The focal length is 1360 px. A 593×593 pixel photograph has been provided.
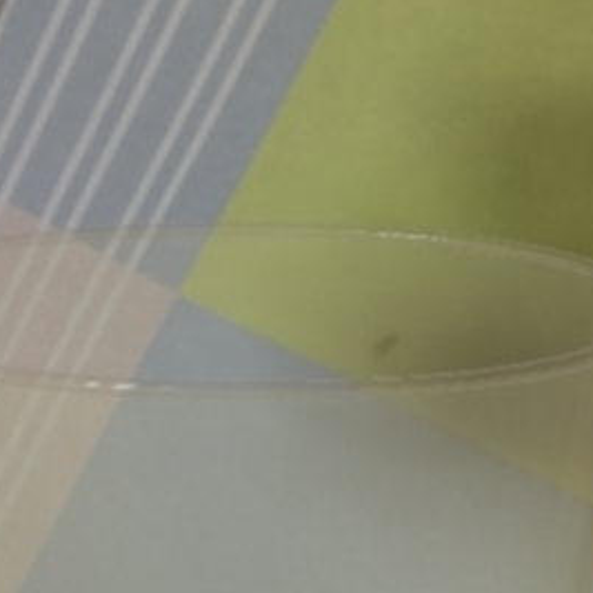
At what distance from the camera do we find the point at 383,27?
0.261m

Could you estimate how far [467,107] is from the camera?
10.44 inches

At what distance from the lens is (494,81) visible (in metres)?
0.263

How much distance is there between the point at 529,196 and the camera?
27.0 cm

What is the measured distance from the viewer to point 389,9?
260 mm

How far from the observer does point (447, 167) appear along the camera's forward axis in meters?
0.269

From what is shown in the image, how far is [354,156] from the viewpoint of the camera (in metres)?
0.270

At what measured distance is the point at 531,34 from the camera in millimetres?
260
